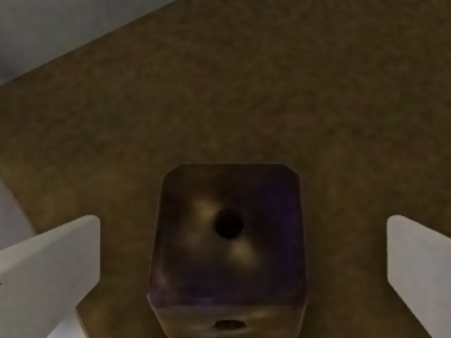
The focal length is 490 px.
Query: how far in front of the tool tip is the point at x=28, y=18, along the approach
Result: 4.7 cm
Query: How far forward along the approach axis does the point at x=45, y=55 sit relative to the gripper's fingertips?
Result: 6.3 cm
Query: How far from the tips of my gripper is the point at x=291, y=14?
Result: 12.1 cm
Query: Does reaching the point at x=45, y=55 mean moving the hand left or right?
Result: left
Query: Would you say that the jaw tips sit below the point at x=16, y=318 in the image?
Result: no
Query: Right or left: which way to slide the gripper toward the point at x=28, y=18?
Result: left
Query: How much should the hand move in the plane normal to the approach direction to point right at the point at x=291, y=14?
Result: right: 2.0 cm and up: 8.4 cm
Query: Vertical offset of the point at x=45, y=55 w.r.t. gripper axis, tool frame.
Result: up: 6.3 cm
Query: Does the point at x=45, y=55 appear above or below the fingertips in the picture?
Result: above
